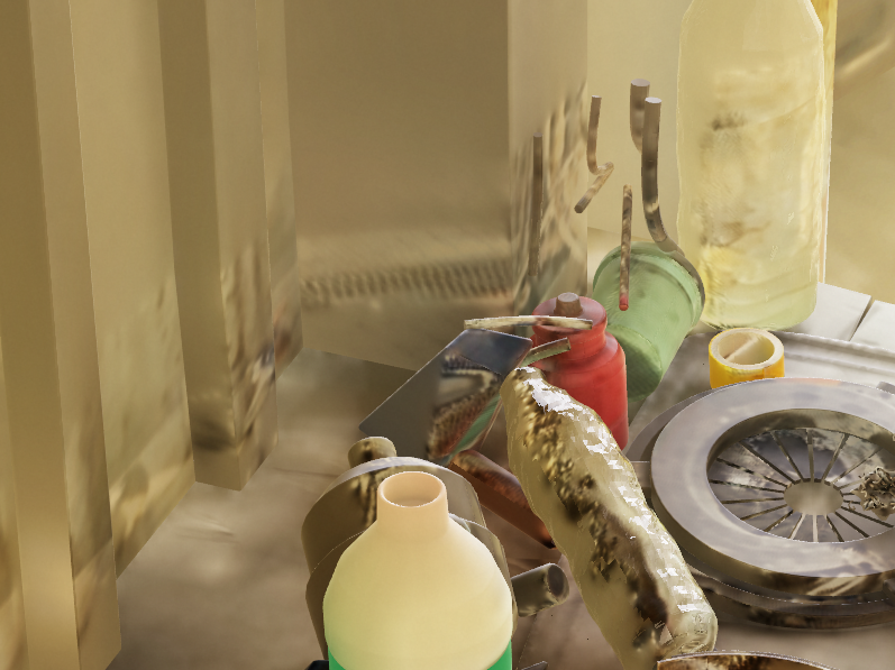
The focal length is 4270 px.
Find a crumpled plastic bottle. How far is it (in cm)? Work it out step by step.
Pixel: (546, 425)
Opposite edges: (558, 549), (645, 501)
Size in the image = sqrt((645 - 558)^2 + (549 - 501)^2) = 99 px
Actual size: about 5.8 cm
Depth = focal length * actual size / size in the image = 4270 * 5.8 / 99 = 250.2 cm
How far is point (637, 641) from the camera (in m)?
2.409
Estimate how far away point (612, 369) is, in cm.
259.3
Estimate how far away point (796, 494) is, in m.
2.596
